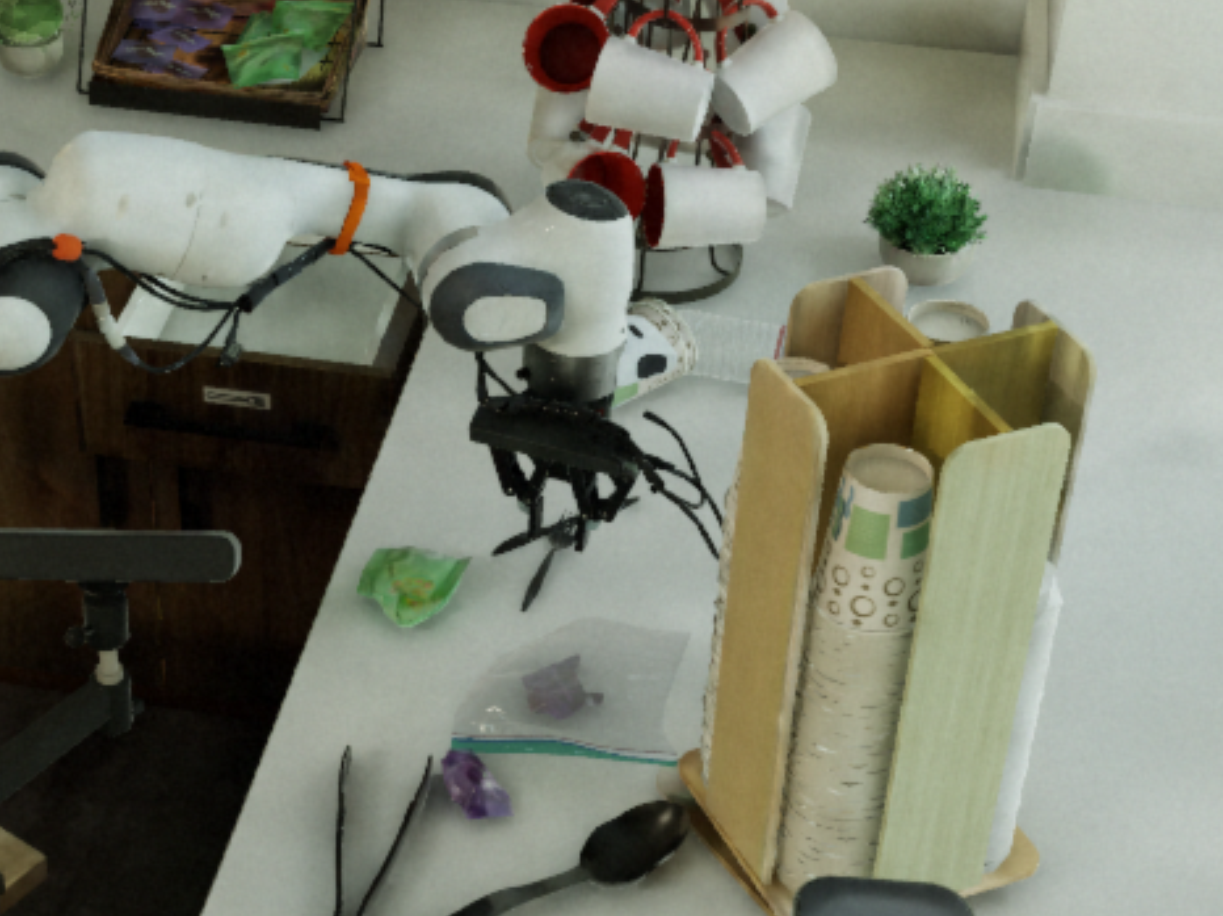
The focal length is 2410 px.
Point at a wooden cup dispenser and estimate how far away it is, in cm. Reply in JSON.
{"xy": [953, 759], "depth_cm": 176.2}
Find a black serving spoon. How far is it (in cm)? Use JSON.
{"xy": [607, 851], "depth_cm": 192.7}
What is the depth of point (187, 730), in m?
3.322
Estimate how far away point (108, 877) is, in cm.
310.1
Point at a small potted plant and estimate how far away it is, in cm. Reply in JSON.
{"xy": [930, 213], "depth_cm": 254.4}
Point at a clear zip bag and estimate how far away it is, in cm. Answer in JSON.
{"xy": [549, 696], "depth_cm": 202.1}
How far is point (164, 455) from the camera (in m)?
2.670
